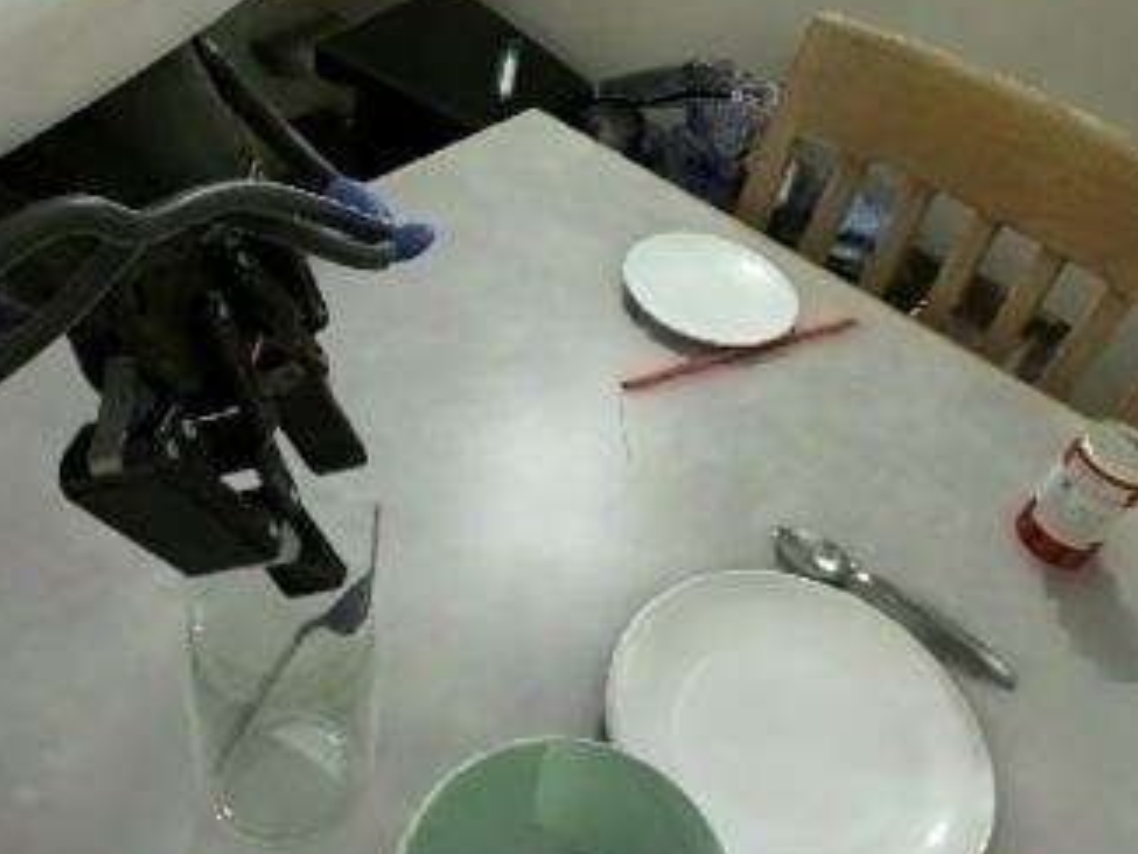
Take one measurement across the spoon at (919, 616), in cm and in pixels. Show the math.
Physical size ≈ 16.4 cm
Endpoints: (773, 529), (1018, 675)
Size in the image = √((1018 - 773)² + (675 - 529)²) = 285 px
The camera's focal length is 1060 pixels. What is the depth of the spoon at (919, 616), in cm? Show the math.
Depth = focal length · physical size / size in the image = 1060 · 16.4 / 285 = 61.0 cm
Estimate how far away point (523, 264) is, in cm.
80.5
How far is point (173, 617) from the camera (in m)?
0.541
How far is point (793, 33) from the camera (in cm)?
176.3
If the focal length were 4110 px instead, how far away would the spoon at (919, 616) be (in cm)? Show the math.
Depth = focal length · physical size / size in the image = 4110 · 16.4 / 285 = 236.5 cm
